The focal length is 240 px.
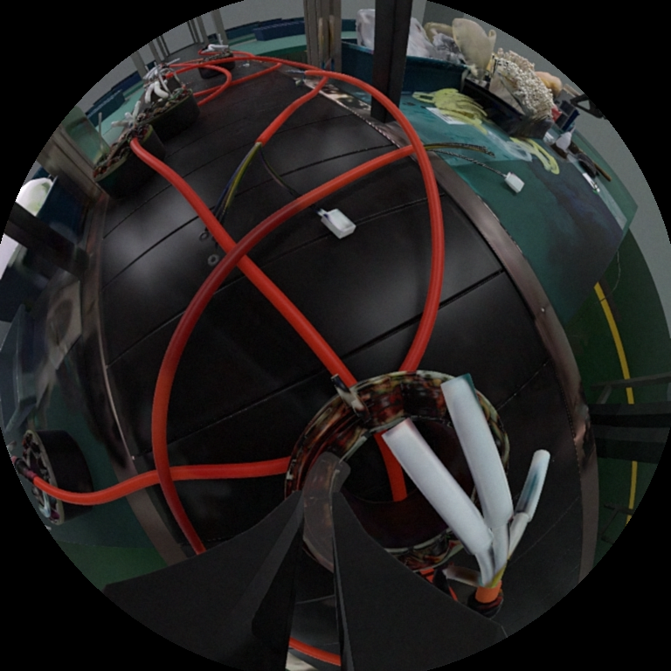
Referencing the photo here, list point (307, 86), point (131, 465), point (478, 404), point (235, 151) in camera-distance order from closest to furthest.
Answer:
point (478, 404)
point (131, 465)
point (235, 151)
point (307, 86)

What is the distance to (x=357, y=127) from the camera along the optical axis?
237 millimetres

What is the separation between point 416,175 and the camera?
21.4 centimetres

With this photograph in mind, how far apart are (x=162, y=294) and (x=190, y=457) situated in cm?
15.1

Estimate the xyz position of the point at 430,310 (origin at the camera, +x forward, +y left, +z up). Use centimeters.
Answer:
(16.0, -6.7, 1.8)

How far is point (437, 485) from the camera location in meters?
0.064

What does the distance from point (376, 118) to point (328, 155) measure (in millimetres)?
125

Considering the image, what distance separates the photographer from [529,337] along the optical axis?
176mm

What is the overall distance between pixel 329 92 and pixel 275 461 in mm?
534

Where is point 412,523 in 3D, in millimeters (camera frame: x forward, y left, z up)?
(107, -46, -112)

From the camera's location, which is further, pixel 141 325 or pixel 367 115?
pixel 367 115

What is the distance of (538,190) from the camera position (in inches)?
8.74

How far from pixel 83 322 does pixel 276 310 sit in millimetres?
277

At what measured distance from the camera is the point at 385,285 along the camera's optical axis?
18.6 centimetres

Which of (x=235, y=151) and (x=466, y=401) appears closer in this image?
(x=466, y=401)

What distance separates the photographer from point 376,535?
0.098 m

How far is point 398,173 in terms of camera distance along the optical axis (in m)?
0.214
